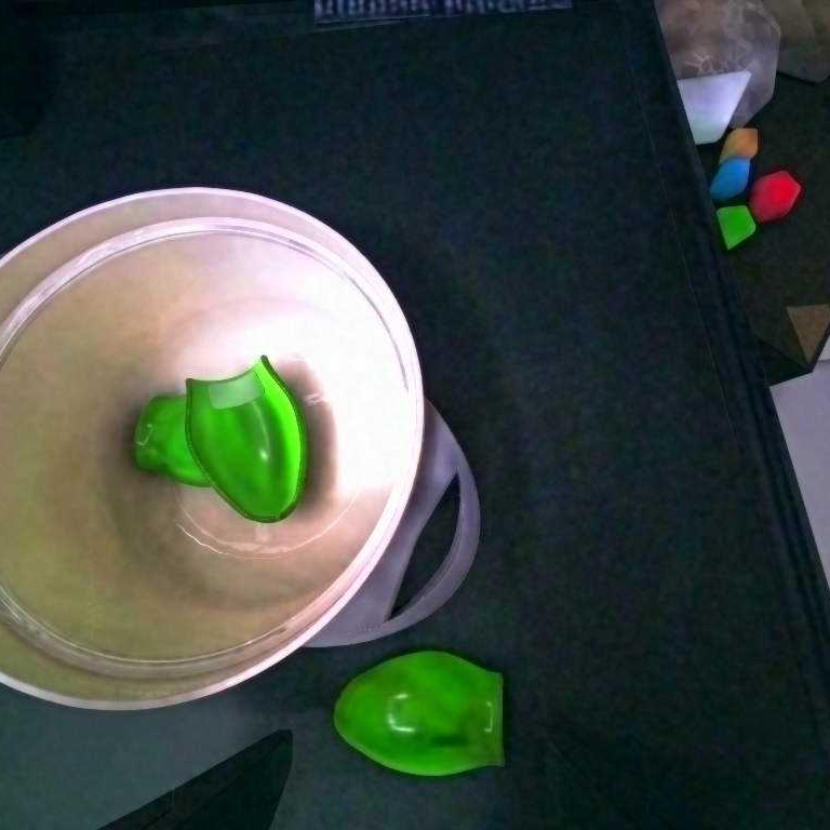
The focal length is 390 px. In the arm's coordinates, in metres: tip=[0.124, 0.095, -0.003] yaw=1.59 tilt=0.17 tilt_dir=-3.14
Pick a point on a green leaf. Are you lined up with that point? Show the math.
Green leaf: pixel (451, 708)
Going straight down, the gripper lands at: (418, 735)
Offset right in the image ≈ 0.009 m
Offset up in the image ≈ 0.006 m
Image right, in the arm's axes = (cos(yaw), sin(yaw)) = (cos(1.59), sin(1.59)) = (-0.019, 1.000)
Image up, in the arm's axes = (-sin(yaw), cos(yaw)) = (-1.000, -0.019)
Move = offset right × image right + offset up × image up = 0.009 × (-0.019, 1.000) + 0.006 × (-1.000, -0.019) = (-0.006, 0.009) m
Target = tip + move = (0.124, 0.095) + (-0.006, 0.009) = (0.118, 0.104) m
Length of the move = √((-0.006)² + 0.009²) = 0.011 m
Lined up (within 0.02 m)? 0.011 < 0.02, so yes
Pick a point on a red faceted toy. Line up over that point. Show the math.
Red faceted toy: pixel (773, 203)
Going straight down, the gripper lands at: (418, 735)
Offset right in the image ≈ 0.235 m
Offset up in the image ≈ 0.262 m
Image right, in the arm's axes = (cos(yaw), sin(yaw)) = (cos(1.59), sin(1.59)) = (-0.019, 1.000)
Image up, in the arm's axes = (-sin(yaw), cos(yaw)) = (-1.000, -0.019)
Move = offset right × image right + offset up × image up = 0.235 × (-0.019, 1.000) + 0.262 × (-1.000, -0.019) = (-0.266, 0.230) m
Target = tip + move = (0.124, 0.095) + (-0.266, 0.230) = (-0.142, 0.325) m
Length of the move = √((-0.266)² + 0.230²) = 0.352 m
Lined up before moving (within 0.02 m)? 0.352 ≥ 0.02, so no
